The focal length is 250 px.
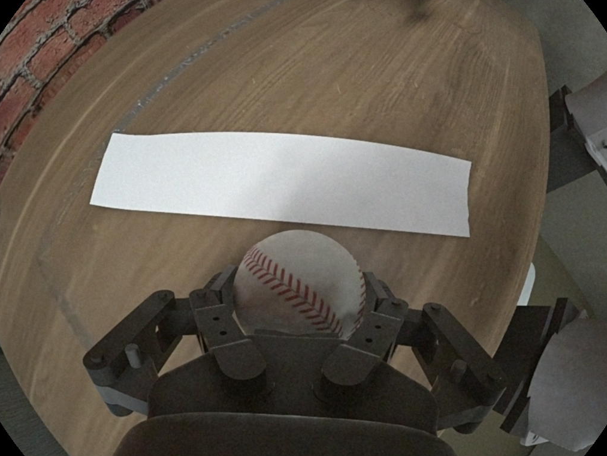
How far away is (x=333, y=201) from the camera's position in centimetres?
19.6

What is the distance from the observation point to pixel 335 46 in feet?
0.796

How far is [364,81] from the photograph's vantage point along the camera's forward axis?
22.9cm

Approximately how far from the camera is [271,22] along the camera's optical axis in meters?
0.254

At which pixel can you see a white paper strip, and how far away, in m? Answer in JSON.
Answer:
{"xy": [316, 173], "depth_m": 0.201}

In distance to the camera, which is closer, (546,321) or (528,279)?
(546,321)

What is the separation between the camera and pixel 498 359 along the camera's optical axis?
0.219 m

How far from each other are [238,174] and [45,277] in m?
0.272

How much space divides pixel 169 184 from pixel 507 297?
340 millimetres

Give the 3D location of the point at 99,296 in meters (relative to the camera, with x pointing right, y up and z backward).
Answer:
(-0.196, -0.065, -0.175)

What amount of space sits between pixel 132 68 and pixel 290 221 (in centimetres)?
31.8

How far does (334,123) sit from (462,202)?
141 mm

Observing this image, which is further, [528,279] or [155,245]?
[528,279]

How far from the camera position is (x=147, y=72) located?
0.768ft

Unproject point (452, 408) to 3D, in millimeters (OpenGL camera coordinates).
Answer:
(45, -54, -51)

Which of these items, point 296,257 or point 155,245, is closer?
point 296,257

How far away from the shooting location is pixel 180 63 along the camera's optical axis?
0.236 metres

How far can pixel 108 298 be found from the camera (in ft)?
0.575
